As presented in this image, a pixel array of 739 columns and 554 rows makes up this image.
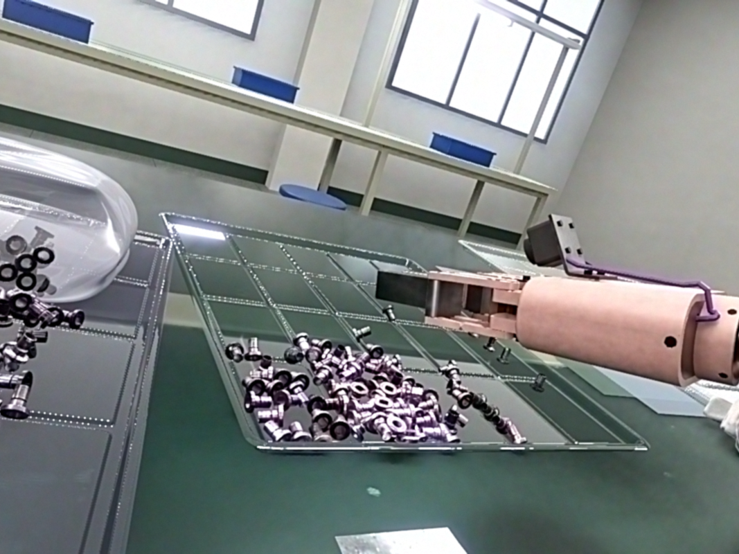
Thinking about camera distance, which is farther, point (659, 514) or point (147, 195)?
point (147, 195)

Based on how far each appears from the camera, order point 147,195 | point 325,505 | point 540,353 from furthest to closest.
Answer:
point 147,195 > point 540,353 > point 325,505

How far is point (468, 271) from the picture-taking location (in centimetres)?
66.4

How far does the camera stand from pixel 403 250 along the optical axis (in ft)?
2.155

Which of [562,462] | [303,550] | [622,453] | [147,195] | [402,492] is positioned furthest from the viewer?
[147,195]

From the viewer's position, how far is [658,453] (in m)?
0.357

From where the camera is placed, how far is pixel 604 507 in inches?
10.98

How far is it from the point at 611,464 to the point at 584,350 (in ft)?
0.270

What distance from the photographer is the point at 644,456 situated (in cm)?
34.8

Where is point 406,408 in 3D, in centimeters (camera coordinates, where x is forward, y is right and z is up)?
(27.9, 1.8, -6.3)

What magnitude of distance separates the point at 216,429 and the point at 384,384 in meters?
0.090

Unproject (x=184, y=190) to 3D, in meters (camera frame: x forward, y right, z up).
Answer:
(0.595, -0.190, 0.089)

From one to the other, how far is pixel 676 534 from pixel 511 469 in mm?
81

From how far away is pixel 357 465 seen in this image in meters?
0.246

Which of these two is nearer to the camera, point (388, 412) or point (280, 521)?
point (280, 521)

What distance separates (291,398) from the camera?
0.262 m

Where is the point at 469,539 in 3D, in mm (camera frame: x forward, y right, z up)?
(224, 38, -101)

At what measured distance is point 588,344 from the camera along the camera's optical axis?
0.932ft

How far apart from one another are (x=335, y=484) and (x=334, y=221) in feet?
1.575

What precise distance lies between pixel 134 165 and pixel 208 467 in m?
0.496

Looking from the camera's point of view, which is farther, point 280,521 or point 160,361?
point 160,361

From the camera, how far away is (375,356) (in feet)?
1.132

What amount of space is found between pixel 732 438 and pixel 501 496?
262 millimetres
